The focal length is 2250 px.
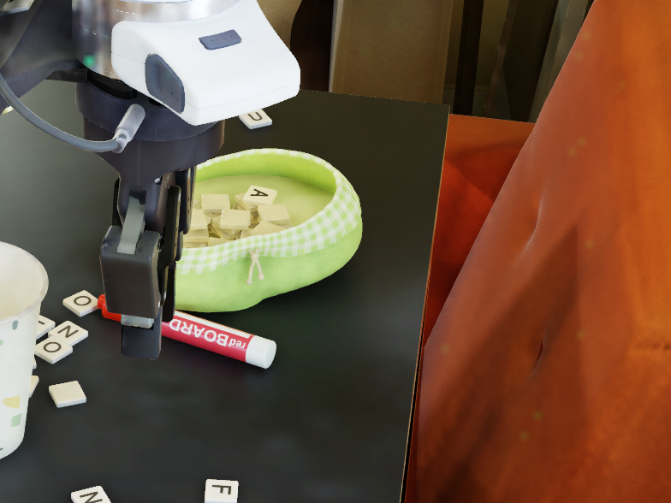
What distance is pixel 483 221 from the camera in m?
2.177

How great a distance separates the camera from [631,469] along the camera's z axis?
5.217ft

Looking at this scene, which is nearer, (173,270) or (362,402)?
(173,270)

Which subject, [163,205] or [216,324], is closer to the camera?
[163,205]

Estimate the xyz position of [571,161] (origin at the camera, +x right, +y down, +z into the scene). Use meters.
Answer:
(0.197, -0.075, 1.886)

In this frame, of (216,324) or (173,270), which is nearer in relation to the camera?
(173,270)

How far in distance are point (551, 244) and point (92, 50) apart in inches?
30.89

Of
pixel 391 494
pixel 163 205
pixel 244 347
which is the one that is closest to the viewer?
pixel 163 205

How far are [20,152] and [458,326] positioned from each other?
1.956 ft

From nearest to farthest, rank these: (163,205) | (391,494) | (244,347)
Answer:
(163,205), (391,494), (244,347)

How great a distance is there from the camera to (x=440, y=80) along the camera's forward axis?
7.846ft

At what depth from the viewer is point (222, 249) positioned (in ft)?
4.666

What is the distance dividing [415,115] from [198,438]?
425 mm

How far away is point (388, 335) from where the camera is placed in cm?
144.4

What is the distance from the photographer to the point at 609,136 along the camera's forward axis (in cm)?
181.8

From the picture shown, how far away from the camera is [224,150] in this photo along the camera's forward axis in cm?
162.2

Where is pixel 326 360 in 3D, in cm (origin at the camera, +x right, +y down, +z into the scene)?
(-0.6, 6.9, 141.7)

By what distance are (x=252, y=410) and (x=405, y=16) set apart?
1.025 meters

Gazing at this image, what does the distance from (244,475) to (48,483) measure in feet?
0.376

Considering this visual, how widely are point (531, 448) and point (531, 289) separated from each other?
0.194m

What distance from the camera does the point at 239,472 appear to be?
1.319 meters

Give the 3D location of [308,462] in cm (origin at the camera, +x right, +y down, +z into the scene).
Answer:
(-1.6, 12.5, 133.1)

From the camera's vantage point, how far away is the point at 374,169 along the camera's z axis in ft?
5.292
